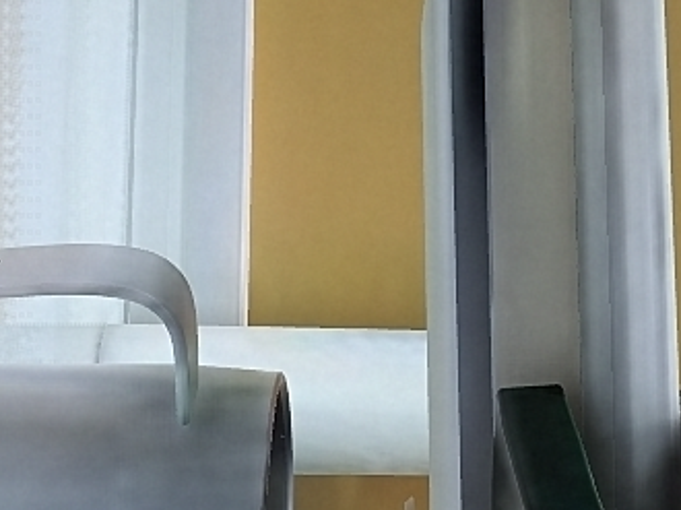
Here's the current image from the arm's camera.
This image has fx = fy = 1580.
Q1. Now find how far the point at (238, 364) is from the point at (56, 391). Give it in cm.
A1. 34.3 centimeters

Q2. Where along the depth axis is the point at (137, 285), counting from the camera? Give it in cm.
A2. 26.2 centimeters

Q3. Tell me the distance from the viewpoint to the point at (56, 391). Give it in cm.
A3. 28.3 centimeters

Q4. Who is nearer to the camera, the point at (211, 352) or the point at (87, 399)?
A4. The point at (87, 399)

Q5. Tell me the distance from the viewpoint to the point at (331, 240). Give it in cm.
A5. 71.8 centimeters

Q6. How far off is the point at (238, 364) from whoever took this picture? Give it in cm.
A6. 62.5 centimeters

